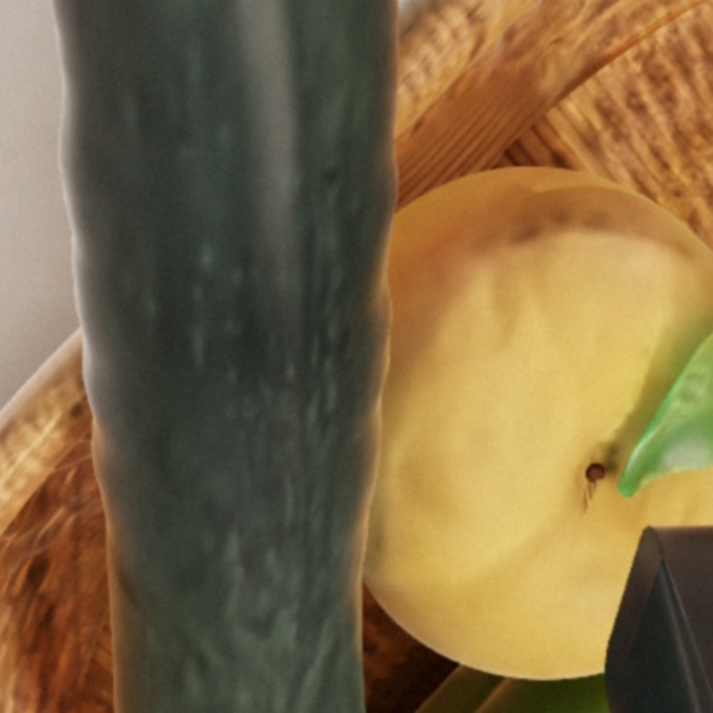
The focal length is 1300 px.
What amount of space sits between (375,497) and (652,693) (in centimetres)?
9.0

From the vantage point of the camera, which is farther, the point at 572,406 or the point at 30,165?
the point at 30,165

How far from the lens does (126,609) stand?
6.33 inches

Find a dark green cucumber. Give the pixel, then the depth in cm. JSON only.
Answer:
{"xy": [267, 76], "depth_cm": 11.9}

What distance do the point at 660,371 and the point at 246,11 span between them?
0.314 ft

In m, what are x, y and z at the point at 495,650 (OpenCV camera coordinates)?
(0.021, 0.044, 0.197)

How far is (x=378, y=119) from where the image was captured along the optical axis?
0.129 metres

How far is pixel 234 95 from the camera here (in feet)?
0.389

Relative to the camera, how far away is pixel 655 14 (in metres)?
0.246

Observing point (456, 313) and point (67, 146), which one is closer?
point (67, 146)

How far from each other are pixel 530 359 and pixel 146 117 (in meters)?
0.078

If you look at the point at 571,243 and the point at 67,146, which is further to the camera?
the point at 571,243

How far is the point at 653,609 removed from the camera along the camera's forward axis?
0.328 ft

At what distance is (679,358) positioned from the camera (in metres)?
0.189

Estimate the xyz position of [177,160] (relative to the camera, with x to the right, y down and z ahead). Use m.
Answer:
(-0.017, -0.018, 0.122)

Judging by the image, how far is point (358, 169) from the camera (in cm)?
12.9

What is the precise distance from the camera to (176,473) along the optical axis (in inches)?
5.57
